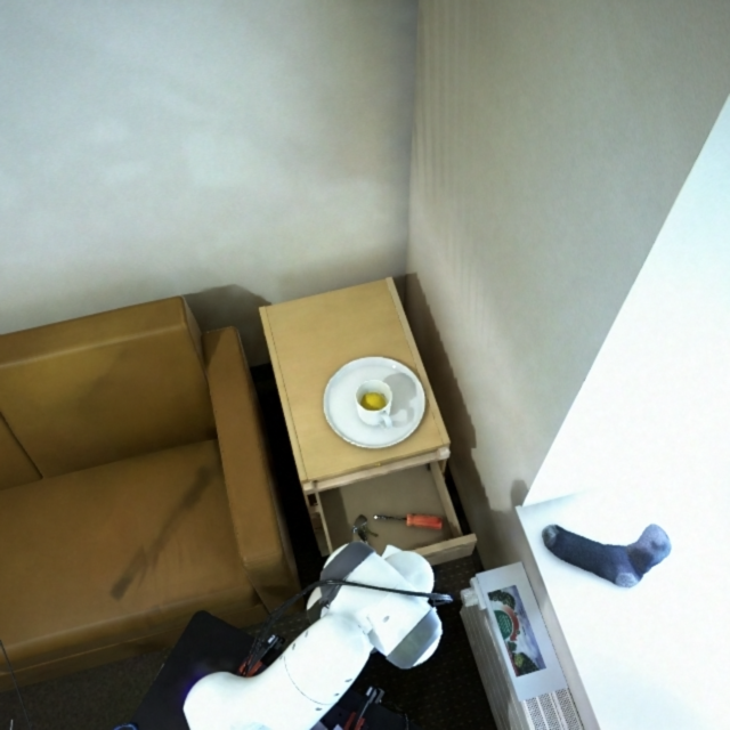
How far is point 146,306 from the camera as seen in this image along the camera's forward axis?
6.452 feet

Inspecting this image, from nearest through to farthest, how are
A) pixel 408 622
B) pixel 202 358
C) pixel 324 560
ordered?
1. pixel 408 622
2. pixel 202 358
3. pixel 324 560

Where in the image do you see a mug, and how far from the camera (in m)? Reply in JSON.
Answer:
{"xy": [382, 387], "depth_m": 1.878}

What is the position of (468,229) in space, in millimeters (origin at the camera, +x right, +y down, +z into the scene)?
(231, -302, 1650)

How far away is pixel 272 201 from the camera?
79.45 inches

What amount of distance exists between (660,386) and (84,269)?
5.027 ft

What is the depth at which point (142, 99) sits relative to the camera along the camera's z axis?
164.2 centimetres

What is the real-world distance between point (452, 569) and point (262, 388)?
0.975 meters

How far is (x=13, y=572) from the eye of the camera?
203.1 cm

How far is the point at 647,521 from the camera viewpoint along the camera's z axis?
1.734 metres

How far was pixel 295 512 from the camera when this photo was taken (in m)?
2.570

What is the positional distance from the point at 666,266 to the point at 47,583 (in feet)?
5.879

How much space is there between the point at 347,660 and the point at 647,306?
669 mm

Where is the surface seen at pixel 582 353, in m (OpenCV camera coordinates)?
(0.351, -0.019, 1.194)

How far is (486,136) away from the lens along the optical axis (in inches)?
54.89

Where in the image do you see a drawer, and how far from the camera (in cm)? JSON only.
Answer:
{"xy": [337, 479], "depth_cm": 188.2}

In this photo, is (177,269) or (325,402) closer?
(325,402)

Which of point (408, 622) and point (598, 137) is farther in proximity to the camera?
point (408, 622)

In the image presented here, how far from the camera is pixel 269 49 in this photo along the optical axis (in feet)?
5.310
